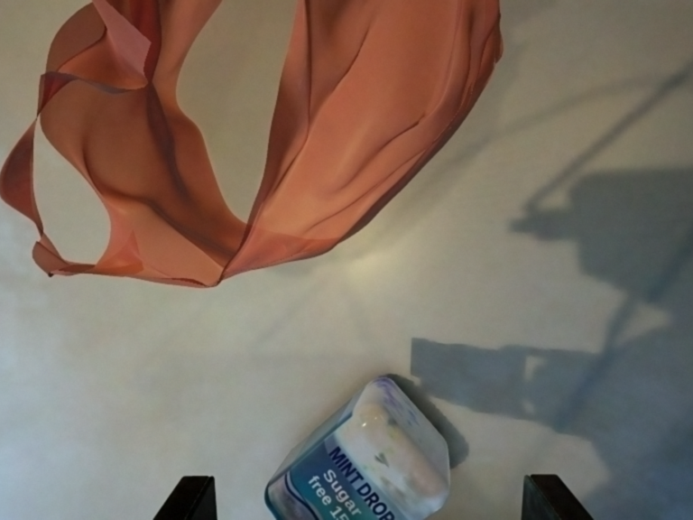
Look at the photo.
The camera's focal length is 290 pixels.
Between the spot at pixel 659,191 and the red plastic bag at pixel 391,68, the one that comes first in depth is the red plastic bag at pixel 391,68.
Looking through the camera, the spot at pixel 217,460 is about 0.225 m away.
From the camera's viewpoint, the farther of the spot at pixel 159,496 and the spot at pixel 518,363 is the spot at pixel 159,496.
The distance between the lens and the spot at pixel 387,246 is 0.174 m.
